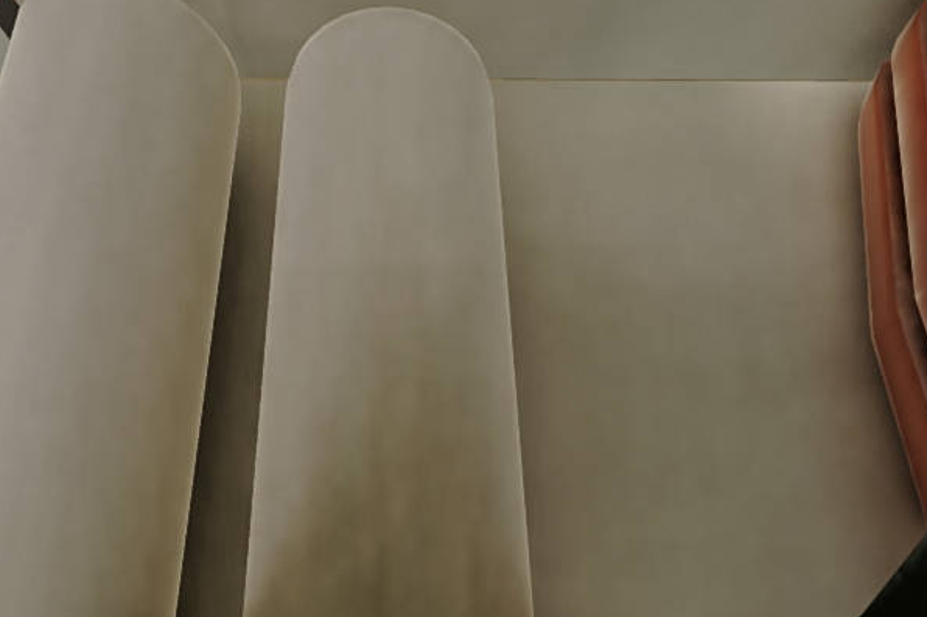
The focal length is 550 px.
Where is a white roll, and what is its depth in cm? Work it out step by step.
Location: (398, 165)
Edge pixels: (258, 437), (517, 417)
Apparent span = sqrt((517 - 258)**2 + (437 - 417)**2) = 260 px
Actual span ~ 5.6 cm
Distance from the camera = focal length * actual span / apparent span = 550 * 5.6 / 260 = 11.8 cm
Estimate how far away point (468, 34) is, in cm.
19.5
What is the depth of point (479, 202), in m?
0.132
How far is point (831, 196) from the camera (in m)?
0.199
